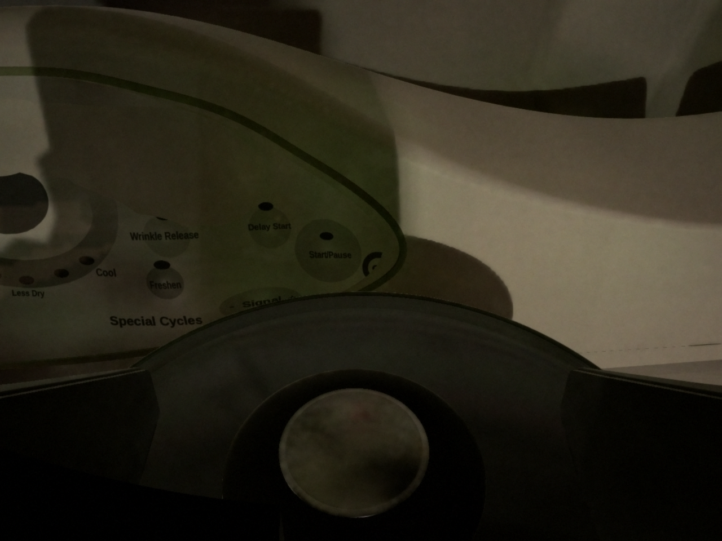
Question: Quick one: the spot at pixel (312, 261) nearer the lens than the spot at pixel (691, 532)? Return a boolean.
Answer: False

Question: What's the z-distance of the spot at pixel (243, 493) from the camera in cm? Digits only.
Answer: 13.8

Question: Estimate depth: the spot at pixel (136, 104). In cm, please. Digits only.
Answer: 31.6

